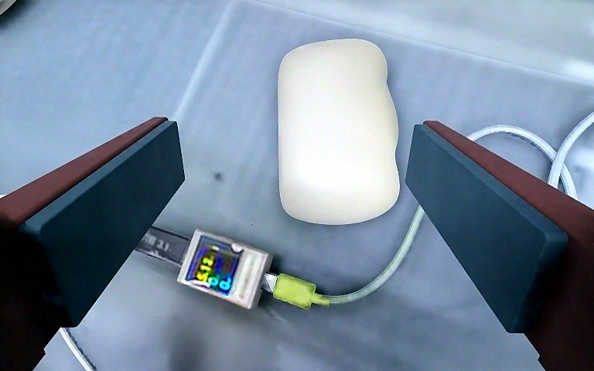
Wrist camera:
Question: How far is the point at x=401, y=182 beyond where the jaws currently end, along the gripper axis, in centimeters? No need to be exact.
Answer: Roughly 4 centimeters.

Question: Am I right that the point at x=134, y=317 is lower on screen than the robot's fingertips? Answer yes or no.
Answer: Yes.

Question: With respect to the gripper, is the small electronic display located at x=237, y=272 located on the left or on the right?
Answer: Left.

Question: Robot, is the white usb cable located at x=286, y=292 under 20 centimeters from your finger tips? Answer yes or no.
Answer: Yes.

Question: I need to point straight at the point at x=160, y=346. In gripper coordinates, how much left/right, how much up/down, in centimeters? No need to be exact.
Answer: Left by 7 centimeters, down by 11 centimeters.

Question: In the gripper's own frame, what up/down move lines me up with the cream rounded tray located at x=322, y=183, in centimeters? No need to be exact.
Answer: Down by 3 centimeters.

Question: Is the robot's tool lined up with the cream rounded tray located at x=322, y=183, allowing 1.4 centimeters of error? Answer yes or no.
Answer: No.

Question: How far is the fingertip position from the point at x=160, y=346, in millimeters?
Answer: Roughly 126 millimeters.

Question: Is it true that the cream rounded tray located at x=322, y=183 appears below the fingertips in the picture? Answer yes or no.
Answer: Yes.

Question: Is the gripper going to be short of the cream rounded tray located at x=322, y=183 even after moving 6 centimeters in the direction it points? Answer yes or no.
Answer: No.

